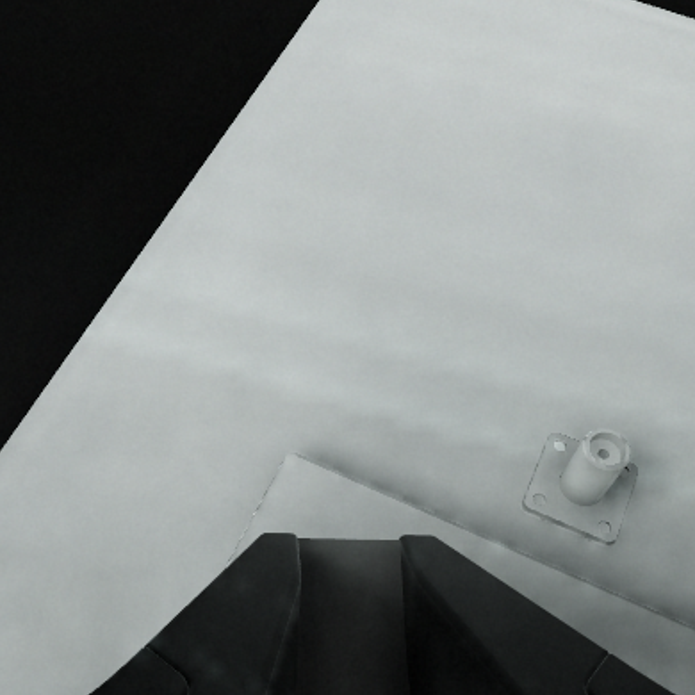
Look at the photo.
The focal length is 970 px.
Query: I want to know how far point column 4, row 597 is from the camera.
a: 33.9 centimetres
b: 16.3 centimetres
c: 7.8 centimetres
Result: b
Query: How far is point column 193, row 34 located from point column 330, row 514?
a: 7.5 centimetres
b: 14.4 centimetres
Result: b
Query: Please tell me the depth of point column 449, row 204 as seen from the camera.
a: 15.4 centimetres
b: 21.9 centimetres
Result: b
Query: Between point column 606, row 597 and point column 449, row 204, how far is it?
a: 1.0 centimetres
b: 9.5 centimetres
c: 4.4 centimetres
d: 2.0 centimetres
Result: b
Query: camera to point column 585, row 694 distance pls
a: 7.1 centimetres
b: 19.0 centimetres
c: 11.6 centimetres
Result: a
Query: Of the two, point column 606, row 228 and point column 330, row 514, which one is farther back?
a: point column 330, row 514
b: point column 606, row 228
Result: b
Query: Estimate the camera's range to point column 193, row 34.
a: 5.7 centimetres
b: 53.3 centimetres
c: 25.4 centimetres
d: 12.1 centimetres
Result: c
